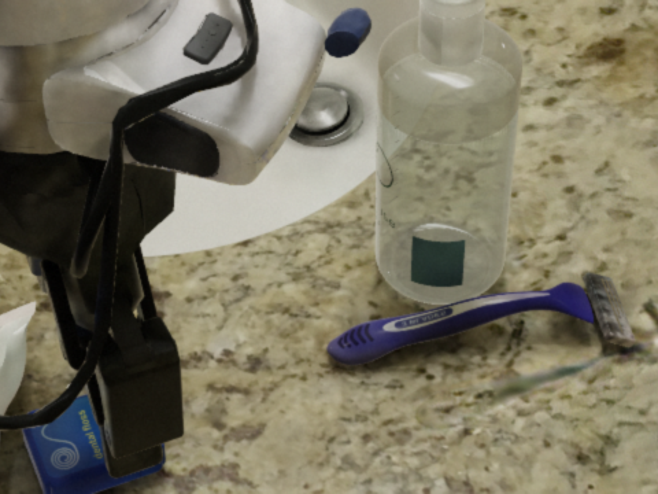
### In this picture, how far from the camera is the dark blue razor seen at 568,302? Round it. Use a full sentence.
The dark blue razor seen at 568,302 sits 78 centimetres from the camera.

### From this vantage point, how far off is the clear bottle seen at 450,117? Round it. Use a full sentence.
In camera coordinates, the clear bottle seen at 450,117 has a depth of 72 centimetres.

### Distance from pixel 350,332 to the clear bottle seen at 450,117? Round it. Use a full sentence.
distance from the clear bottle seen at 450,117 to pixel 350,332 is roughly 12 centimetres

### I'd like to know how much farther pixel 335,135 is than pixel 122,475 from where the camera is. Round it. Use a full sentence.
With pixel 122,475 set to zero depth, pixel 335,135 sits at 39 centimetres.

